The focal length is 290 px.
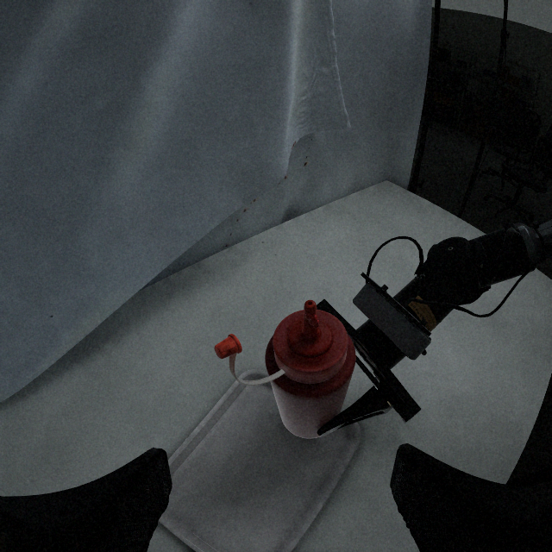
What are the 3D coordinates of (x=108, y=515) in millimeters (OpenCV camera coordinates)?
(-41, 58, 43)

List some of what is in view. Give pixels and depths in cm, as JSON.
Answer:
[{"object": "red sauce bottle", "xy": [314, 413], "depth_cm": 21.3}]

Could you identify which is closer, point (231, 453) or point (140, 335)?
point (231, 453)

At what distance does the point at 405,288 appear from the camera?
0.28m

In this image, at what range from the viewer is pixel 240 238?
0.63 metres

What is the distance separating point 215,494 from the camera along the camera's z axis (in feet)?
0.90

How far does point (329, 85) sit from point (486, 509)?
0.59 metres

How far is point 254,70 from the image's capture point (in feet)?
1.11

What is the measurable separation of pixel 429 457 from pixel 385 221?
697 millimetres

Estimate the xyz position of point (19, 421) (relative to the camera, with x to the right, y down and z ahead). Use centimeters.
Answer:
(-44.9, 25.4, 30.7)

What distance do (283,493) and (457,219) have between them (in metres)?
0.81

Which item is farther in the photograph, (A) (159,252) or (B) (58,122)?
(A) (159,252)

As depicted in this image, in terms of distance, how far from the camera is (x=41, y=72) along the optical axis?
0.615 ft

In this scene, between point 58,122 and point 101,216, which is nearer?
point 58,122

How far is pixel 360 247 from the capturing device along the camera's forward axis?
2.025 feet

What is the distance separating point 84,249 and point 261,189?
0.987ft

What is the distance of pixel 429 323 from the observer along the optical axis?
0.838 feet

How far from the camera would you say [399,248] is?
0.61 meters
